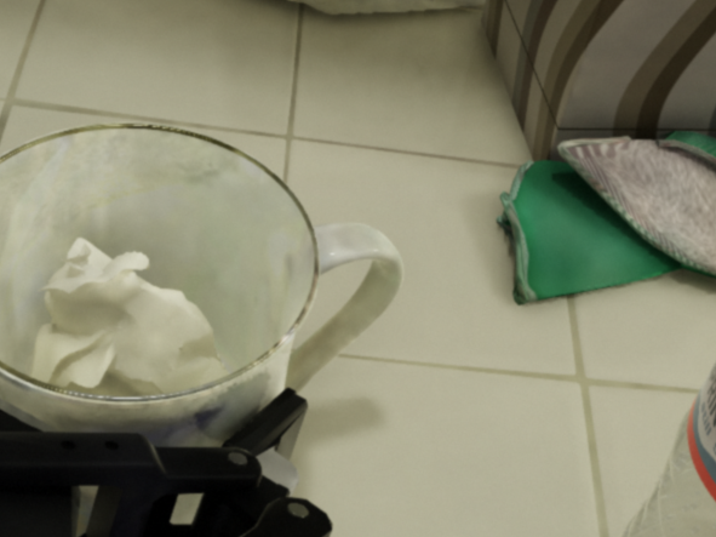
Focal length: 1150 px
Query: Measure how far pixel (x=583, y=336) and pixel (x=570, y=43) are from each other. I need it in millimeters. Number only.
Result: 114
Query: ok so pixel (x=570, y=43) and pixel (x=406, y=533), which one is further away from the camera in this shot
Result: pixel (x=570, y=43)
Query: For this image, is the camera closer to pixel (x=390, y=498) or not, when compared with pixel (x=583, y=336)? (Y/N)
Result: Y
Query: What's the distance to pixel (x=313, y=121) from the camera position? I need it in millimeters. Number only.
Result: 484
Query: Estimate depth: pixel (x=400, y=126). I need it in millimeters. Number only.
Result: 490
